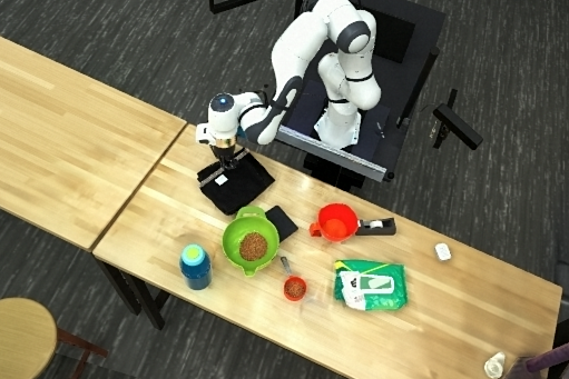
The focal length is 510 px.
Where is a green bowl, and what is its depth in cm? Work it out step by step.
Position in the image: (248, 232)
Endpoints: (229, 261), (270, 221)
Apparent size = √((270 - 229)² + (261 - 221)²) = 57 px
Actual size ≈ 19.4 cm
Distance from the camera = focal length · actual size / apparent size = 510 · 19.4 / 57 = 173.6 cm
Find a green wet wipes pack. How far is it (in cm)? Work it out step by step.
Position in the image: (359, 293)
Endpoints: (335, 283), (406, 286)
Apparent size = √((406 - 335)² + (286 - 283)²) = 71 px
Actual size ≈ 24.4 cm
Distance from the camera = focal length · actual size / apparent size = 510 · 24.4 / 71 = 175.3 cm
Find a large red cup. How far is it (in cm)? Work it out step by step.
Position in the image: (342, 221)
Endpoints: (318, 217), (357, 228)
Apparent size = √((357 - 318)² + (228 - 217)²) = 41 px
Actual size ≈ 14.0 cm
Distance from the camera = focal length · actual size / apparent size = 510 · 14.0 / 41 = 174.1 cm
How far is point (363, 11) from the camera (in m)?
1.531
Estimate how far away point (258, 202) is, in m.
1.820
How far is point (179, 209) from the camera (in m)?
1.764
